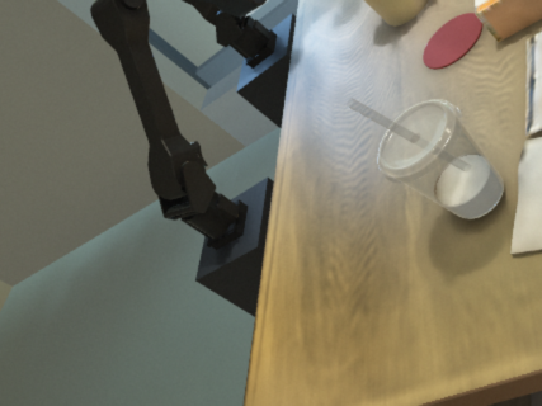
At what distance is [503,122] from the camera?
2.377ft

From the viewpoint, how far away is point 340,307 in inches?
29.75

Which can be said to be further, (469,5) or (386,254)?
(469,5)

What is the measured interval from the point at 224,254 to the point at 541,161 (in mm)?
516

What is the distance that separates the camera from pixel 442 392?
0.594m

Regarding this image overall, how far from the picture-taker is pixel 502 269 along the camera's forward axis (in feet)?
2.030

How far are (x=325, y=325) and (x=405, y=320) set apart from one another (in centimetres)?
11.5

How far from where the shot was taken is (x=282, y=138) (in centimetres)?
108.4

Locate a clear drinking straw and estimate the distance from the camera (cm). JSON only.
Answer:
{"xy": [376, 116], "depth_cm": 60.8}

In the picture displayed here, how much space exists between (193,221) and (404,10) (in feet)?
1.435

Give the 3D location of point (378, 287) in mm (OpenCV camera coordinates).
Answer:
(118, 92, 728)

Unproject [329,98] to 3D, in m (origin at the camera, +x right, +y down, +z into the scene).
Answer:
(0.091, -0.163, 1.042)

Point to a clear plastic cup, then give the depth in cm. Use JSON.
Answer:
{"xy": [481, 192], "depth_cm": 64.7}

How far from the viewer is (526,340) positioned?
560mm

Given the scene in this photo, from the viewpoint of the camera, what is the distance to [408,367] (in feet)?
2.092

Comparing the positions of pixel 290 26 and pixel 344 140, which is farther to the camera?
pixel 290 26

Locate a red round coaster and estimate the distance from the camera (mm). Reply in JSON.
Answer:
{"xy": [457, 46], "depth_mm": 858}

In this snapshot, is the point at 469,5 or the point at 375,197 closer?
the point at 375,197

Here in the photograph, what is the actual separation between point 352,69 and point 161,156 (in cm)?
32.4

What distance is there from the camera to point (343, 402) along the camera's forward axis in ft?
2.212
